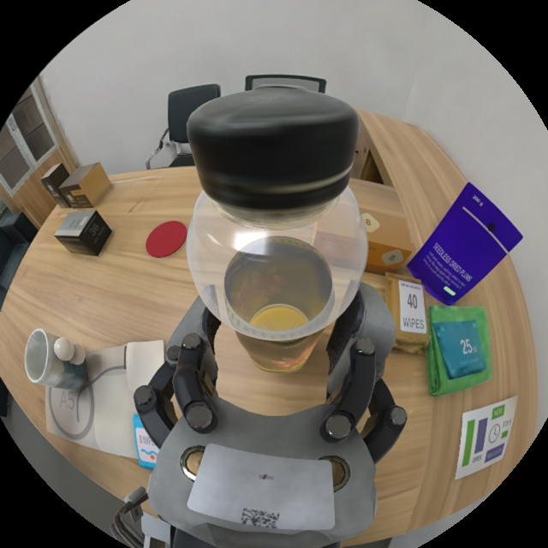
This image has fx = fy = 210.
- i need the depth for the teal sachet near <453, 349>
In centimetres, please.
- approx. 23.5 centimetres
- What's the distance to the point at <354, 356> from the camera position (centimetres)?
- approx. 7.1 centimetres
- What is the depth value of the black box near <90, 239> (centimetres)?
- approx. 33.3 centimetres
- At what distance from the camera does the point at <373, 398> appear (centimetres)?
- approx. 7.5 centimetres
- Estimate depth: the point at <98, 175>. In centimetres, please.
- approx. 43.4 centimetres
- quick q: the point at <109, 408> farther from cam than the point at <97, 248>? Yes or no?
- no
